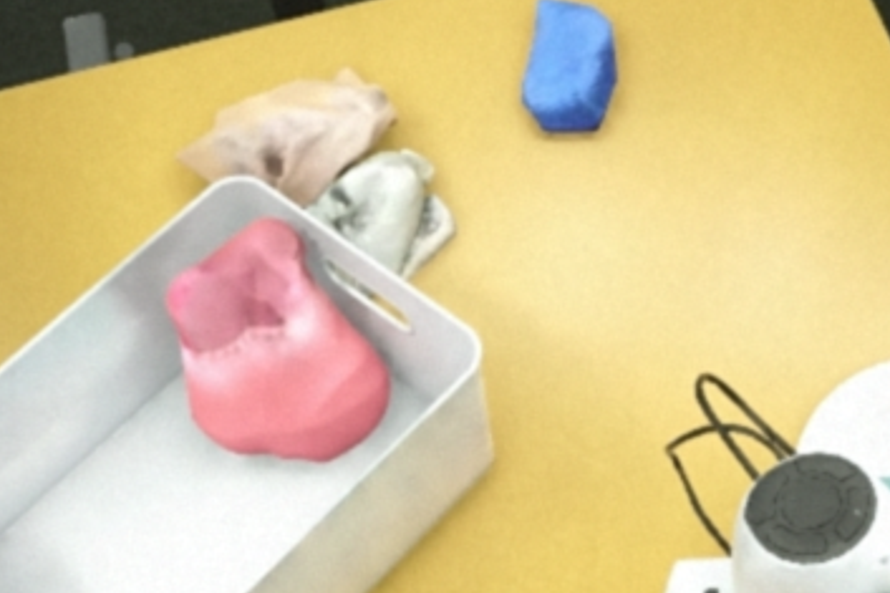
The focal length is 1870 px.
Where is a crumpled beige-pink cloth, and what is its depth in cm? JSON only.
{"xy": [313, 114], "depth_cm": 164.4}
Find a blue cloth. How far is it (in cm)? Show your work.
Position in the image: (550, 84)
Opposite edges: (529, 60), (617, 77)
Size in pixels = sqrt((617 - 529)**2 + (77 - 60)**2) = 90 px
True size ~ 8.6 cm
Distance from the camera = focal length * true size / size in pixels = 1870 * 8.6 / 90 = 178.7 cm
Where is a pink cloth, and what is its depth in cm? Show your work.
Position in the image: (321, 402)
Opposite edges: (201, 260), (333, 459)
Size in pixels = sqrt((333 - 201)**2 + (459 - 260)**2) = 239 px
True size ~ 19.5 cm
Distance from the camera = focal length * true size / size in pixels = 1870 * 19.5 / 239 = 152.6 cm
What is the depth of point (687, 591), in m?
1.128
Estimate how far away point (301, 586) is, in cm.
138.8
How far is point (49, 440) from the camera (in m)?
1.513
